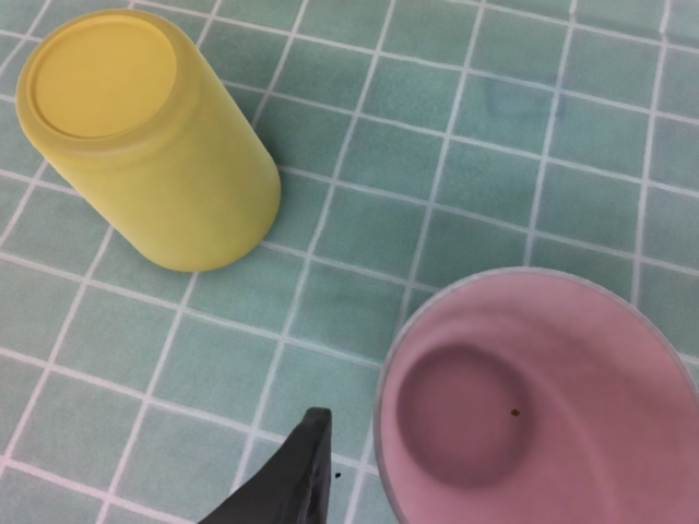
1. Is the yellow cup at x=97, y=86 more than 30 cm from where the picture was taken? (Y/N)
N
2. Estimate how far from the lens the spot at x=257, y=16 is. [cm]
24 cm
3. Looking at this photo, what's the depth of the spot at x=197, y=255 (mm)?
182 mm
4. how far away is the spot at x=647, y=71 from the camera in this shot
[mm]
221 mm
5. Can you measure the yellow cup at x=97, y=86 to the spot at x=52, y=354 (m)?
0.12 m
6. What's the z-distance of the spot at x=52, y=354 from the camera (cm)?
19 cm
